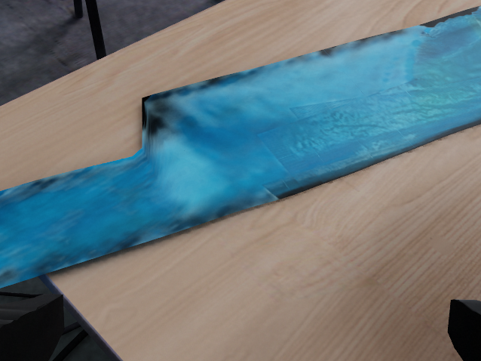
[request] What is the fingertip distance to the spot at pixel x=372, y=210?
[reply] 248 millimeters
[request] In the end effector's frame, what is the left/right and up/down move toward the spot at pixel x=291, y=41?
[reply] right: 24 millimeters / up: 52 millimeters
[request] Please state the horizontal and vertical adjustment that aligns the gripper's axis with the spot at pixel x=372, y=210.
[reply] right: 67 millimeters / down: 47 millimeters
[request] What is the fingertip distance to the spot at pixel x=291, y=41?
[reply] 386 millimeters
